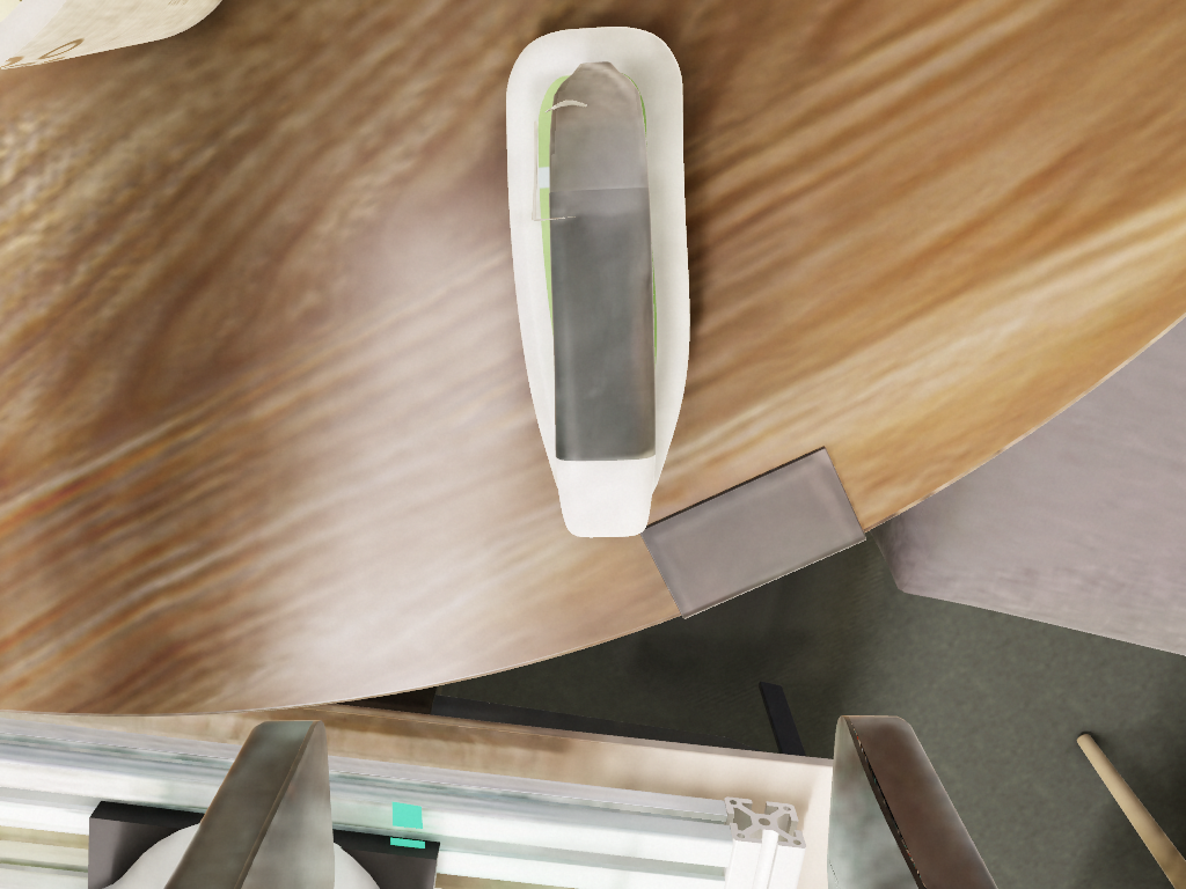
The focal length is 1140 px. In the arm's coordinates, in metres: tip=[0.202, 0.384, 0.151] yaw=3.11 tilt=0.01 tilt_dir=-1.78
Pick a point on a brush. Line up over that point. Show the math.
Brush: at (626, 193)
Spot straight below the gripper: (584, 472)
Error right in the image ≈ 0.007 m
Error up in the image ≈ 0.052 m
Image right, in the arm's axes = (cos(yaw), sin(yaw)) = (cos(3.11), sin(3.11)) = (-1.000, 0.032)
Image up, in the arm's axes = (-sin(yaw), cos(yaw)) = (-0.032, -1.000)
Move = error right × image right + error up × image up = 0.007 × (-1.000, 0.032) + 0.052 × (-0.032, -1.000) = (-0.009, -0.052) m
Target = tip + move = (0.202, 0.384) + (-0.009, -0.052) = (0.193, 0.332) m
Length of the move = √((-0.009)² + (-0.052)²) = 0.053 m
Lined up to begin with (within 0.02 m)? 0.053 ≥ 0.02, so no
